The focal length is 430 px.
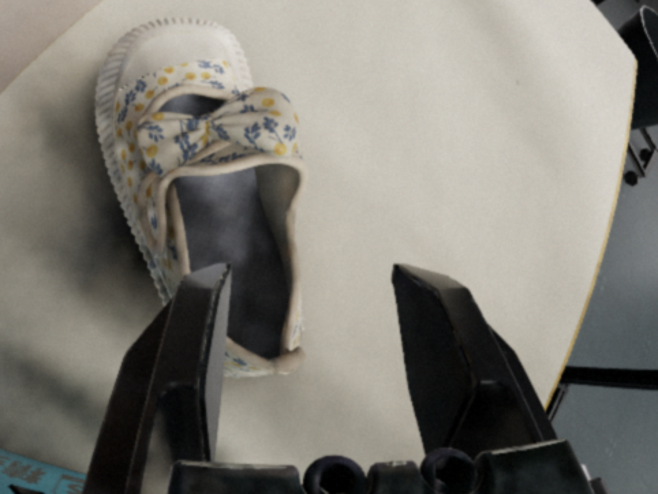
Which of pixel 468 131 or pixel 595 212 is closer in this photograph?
pixel 468 131

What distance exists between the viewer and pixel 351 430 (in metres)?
0.223

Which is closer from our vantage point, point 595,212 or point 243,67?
point 243,67

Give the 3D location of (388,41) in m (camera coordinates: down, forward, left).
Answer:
(-0.142, 0.276, -0.044)

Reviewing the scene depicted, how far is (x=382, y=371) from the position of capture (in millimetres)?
235

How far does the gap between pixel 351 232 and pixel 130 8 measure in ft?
0.620

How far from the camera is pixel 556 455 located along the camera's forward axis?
0.033 metres

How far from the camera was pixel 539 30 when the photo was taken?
0.355m

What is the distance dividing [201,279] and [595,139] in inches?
16.03

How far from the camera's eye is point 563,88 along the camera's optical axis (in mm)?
349

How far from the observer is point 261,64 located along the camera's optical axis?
23.8cm

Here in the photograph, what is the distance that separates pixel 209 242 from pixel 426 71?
0.640 feet

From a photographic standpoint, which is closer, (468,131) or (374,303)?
(374,303)

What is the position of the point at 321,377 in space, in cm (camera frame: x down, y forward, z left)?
(6.9, 22.1, 0.3)

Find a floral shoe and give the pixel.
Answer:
(223, 168)

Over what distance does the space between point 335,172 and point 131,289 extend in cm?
12.7

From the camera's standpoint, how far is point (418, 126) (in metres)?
0.272

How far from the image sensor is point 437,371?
0.078 meters
